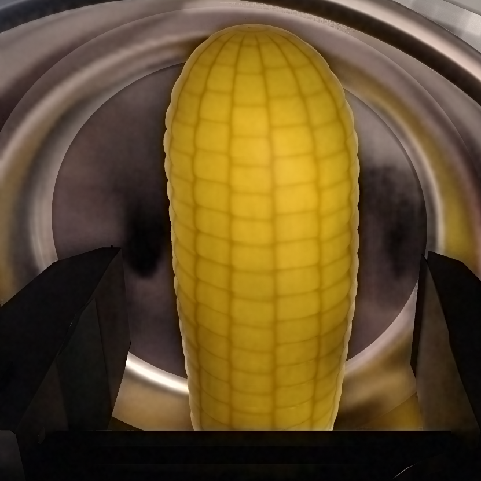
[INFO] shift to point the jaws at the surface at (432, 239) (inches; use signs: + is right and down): [1.3, -0.3]
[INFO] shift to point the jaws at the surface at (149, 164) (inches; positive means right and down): [-0.9, -0.9]
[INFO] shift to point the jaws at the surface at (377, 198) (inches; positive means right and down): [0.8, -0.7]
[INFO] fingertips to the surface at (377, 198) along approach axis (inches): 0.5
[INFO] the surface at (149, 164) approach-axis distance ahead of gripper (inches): 0.5
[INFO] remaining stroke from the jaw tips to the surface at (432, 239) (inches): 0.5
